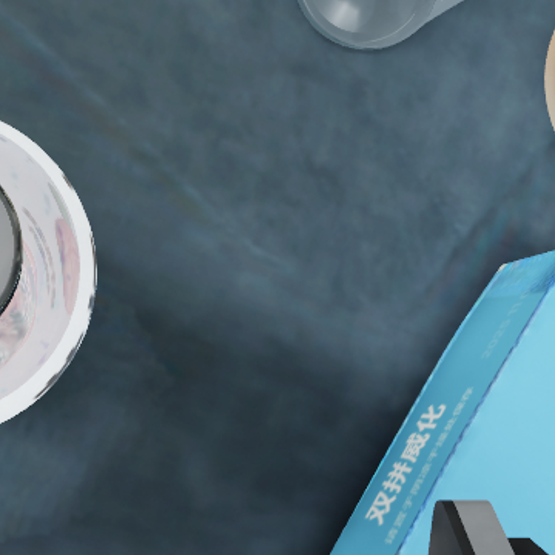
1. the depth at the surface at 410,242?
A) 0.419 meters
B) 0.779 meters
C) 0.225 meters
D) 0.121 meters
A
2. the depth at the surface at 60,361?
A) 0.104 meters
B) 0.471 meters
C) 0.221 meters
C
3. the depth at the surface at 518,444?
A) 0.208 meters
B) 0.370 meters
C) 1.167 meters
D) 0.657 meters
B
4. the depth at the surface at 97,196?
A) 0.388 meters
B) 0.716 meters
A
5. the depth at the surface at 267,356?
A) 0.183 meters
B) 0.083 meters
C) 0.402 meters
C
